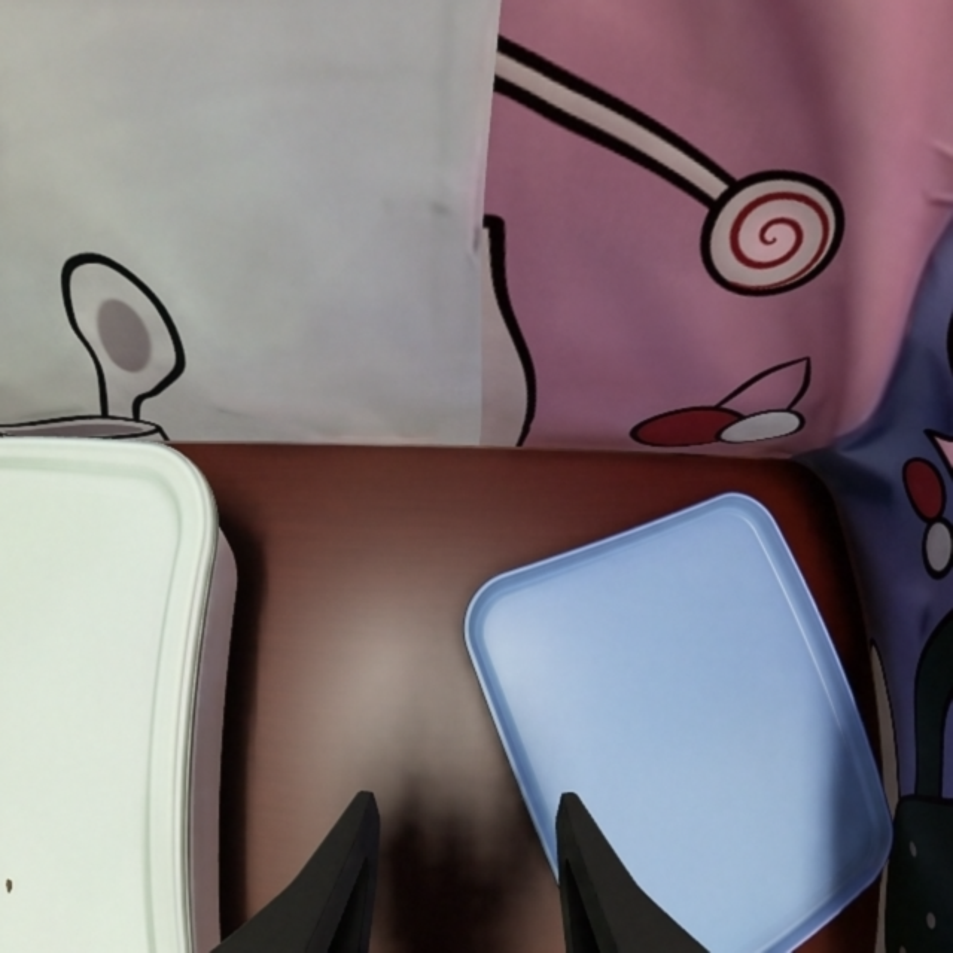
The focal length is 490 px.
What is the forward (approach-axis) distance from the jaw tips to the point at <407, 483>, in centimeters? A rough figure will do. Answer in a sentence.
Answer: The forward distance from the fingertips along the gripper's axis to the point at <407, 483> is 22 cm.
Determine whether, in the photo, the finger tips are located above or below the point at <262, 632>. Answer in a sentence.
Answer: The finger tips appear below the point at <262, 632> in the photo.
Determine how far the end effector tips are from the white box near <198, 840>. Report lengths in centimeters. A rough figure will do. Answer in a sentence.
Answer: From the end effector fingertips to the white box near <198, 840> it is 16 cm.
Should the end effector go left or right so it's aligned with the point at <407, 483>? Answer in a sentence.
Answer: In the photo, the point at <407, 483> is found to the left of the gripper.
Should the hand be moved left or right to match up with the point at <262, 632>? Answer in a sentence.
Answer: Compared with the jaws, the point at <262, 632> is off to the left.
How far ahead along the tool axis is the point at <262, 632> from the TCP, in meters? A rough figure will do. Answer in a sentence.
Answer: Along where the gripper points, the separation between its tips and the point at <262, 632> is 0.14 m.
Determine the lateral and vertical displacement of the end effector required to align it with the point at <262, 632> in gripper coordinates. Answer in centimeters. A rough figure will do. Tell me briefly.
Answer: Go 12 cm to the left and 7 cm down.
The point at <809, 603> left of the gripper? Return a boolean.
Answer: false
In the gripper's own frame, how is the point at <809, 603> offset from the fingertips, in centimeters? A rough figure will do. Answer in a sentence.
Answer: Go 22 cm to the right, 7 cm down and 16 cm forward.
